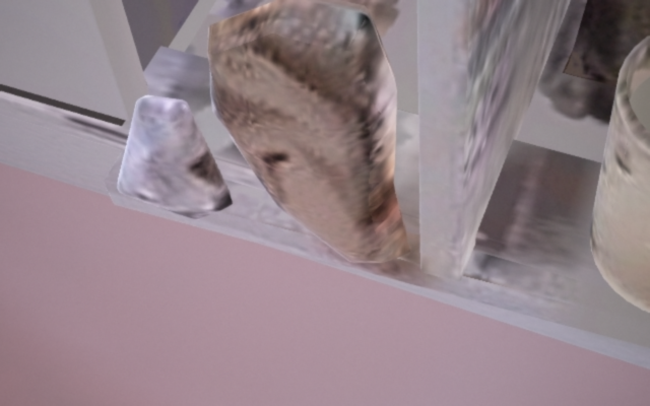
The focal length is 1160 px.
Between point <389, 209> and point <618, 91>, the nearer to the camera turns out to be point <618, 91>.
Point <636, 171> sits 436 mm from the camera.
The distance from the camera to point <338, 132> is 456 mm.
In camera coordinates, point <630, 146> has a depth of 432 mm.
